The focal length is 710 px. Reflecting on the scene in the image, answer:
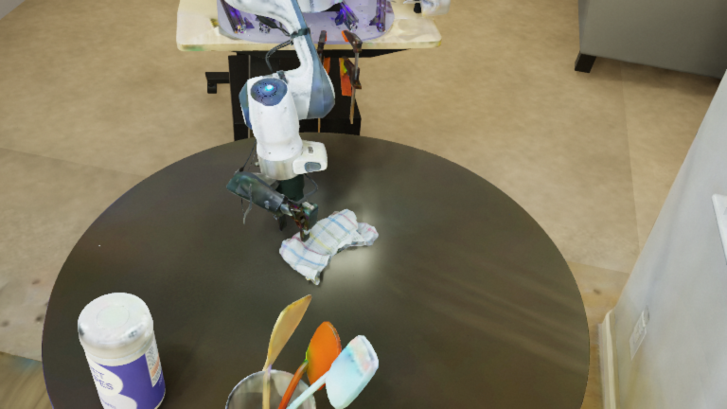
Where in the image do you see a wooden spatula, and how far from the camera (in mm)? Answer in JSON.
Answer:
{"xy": [290, 324], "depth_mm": 1073}

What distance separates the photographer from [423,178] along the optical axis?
1718 millimetres

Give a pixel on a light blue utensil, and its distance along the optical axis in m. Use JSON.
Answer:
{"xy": [342, 378], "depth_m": 1.039}

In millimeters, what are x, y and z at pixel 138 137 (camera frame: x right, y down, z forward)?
(-931, -276, 2951)

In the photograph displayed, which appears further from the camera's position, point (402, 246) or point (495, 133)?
point (495, 133)

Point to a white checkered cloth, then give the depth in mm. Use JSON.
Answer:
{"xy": [304, 256], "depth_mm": 1494}

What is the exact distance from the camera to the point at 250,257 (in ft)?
4.88

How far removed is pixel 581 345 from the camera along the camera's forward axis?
4.516 feet

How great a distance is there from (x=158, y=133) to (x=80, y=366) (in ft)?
6.08

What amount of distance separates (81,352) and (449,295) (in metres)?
0.71

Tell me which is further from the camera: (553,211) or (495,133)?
(495,133)

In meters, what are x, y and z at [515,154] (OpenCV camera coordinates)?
(0.649, -0.212, 3.042)

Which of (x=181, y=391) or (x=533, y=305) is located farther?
(x=533, y=305)

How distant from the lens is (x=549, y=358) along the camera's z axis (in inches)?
53.07

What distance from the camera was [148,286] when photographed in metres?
1.41

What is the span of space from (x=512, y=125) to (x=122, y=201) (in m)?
2.05

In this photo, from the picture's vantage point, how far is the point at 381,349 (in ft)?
4.38

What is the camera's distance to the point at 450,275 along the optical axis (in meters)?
1.49

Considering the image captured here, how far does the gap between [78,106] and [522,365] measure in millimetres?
2438

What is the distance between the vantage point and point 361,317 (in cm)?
138.9
